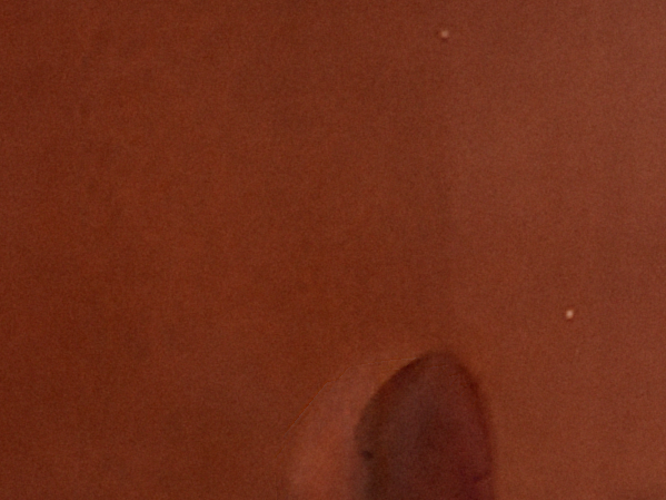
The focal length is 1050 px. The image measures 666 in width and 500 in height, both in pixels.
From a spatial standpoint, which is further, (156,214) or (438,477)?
(438,477)

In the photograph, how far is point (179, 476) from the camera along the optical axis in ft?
0.507

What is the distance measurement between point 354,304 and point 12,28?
5.7 centimetres

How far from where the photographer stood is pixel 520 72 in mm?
149

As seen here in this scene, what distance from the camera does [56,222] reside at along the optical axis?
0.468 ft

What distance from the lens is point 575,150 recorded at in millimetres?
154

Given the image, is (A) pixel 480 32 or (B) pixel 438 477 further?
(B) pixel 438 477

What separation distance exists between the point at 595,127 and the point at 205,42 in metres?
0.057

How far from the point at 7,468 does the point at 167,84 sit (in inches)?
2.21

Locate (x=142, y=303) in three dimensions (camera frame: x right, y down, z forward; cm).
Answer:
(-2.5, 0.7, 14.7)

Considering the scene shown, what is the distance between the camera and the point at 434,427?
0.538ft

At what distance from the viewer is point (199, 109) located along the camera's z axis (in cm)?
14.2

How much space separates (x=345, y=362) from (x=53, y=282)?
4.1 centimetres

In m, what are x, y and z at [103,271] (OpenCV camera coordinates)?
(-0.030, 0.003, 0.145)

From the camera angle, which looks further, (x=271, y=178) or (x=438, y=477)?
(x=438, y=477)

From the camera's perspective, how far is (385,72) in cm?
14.6

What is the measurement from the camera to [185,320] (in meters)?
0.149

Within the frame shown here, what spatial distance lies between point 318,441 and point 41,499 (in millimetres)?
39

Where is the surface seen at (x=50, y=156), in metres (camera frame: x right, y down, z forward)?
(-0.035, -0.012, 0.140)

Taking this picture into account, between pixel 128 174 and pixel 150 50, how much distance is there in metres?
0.016

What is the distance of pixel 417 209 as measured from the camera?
151 millimetres
